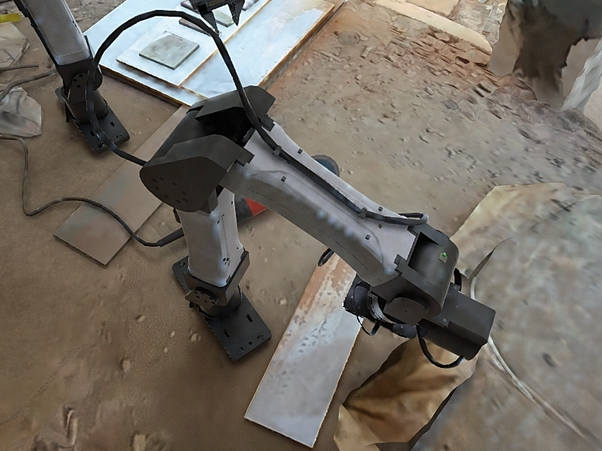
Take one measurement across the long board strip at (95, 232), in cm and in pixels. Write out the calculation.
Actual span ~ 7.8 cm
Edges: (79, 250), (111, 215)
Span in the image = sqrt((111 - 79)**2 + (250 - 215)**2) = 47 px
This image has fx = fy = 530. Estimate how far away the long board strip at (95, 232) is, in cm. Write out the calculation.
Distance = focal length * actual span / span in the image = 530 * 7.8 / 47 = 88.0 cm
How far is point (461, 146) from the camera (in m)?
1.039
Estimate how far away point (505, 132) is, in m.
1.050
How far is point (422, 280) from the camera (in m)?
0.493
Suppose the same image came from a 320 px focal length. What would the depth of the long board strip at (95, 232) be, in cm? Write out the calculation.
Distance = focal length * actual span / span in the image = 320 * 7.8 / 47 = 53.1 cm
